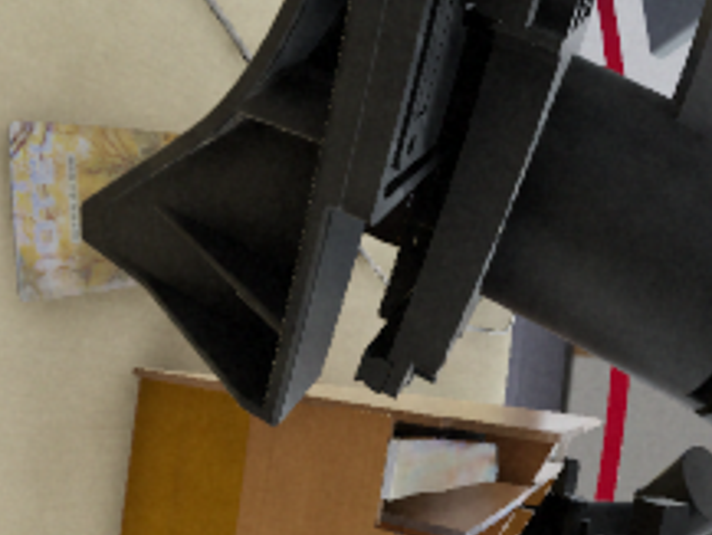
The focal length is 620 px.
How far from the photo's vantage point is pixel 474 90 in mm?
116

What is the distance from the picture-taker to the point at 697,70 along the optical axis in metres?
0.101

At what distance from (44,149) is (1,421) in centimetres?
8.2

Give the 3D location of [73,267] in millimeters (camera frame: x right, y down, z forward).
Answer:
(-85, -1, 175)

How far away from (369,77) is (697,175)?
2.45 inches

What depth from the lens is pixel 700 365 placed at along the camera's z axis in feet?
0.345

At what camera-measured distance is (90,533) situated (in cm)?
18.1

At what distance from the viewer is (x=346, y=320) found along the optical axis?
1.105 feet

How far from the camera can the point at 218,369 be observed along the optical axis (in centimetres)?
12.8

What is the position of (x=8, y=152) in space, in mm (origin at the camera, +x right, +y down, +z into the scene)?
(-97, -36, 156)

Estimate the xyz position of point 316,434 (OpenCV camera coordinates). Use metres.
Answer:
(-0.010, 0.045, 0.163)

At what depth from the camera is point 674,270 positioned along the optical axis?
0.101 metres

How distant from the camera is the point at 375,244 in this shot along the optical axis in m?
0.369

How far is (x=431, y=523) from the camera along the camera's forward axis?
149 mm
